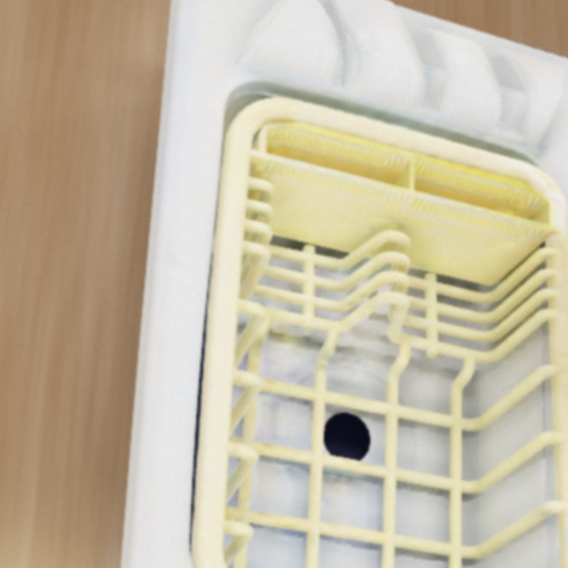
The estimated distance from the point at (292, 365) to the yellow dish rack seen at (491, 216) is 9.0cm.
The distance between the lens and the point at (349, 475) is 58.5cm.
The estimated depth of the point at (397, 8) from the camera is 61.6cm.
The distance from the camera to the yellow dish rack seen at (491, 216) is 58.2cm.
Between the point at (181, 535) and the point at (292, 365), the greater distance from the camera belongs to the point at (292, 365).
Taking depth into account, the point at (397, 8) and the point at (437, 137) are 5.2cm apart.
